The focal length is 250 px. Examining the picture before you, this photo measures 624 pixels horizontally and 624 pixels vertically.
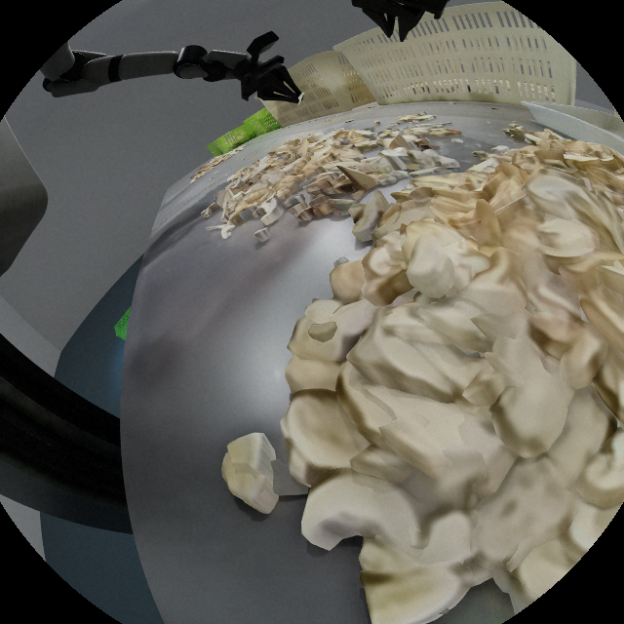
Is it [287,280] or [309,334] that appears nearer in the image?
[309,334]

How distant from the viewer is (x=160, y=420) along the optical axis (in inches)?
3.58

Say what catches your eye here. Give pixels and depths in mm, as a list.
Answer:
- heap slice (508, 510): 27 mm

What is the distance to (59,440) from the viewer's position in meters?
0.113

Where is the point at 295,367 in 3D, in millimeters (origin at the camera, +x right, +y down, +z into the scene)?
(-5, 16, 74)

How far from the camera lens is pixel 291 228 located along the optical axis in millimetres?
152

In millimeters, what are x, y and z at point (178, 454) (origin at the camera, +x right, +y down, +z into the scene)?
(-51, 55, 76)

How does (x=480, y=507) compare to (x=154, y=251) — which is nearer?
(x=480, y=507)

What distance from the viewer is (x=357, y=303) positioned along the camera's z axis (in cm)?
8.0

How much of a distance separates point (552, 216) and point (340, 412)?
87mm

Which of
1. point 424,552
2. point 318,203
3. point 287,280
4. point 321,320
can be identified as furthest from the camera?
point 318,203

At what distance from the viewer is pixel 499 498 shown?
31mm

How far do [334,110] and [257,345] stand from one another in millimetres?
757

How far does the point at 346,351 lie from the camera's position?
7.2cm

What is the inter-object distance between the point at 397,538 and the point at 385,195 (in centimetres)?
15.8

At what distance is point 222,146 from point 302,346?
4.874ft

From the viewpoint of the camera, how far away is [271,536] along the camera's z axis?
49mm

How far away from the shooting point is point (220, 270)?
0.505 feet
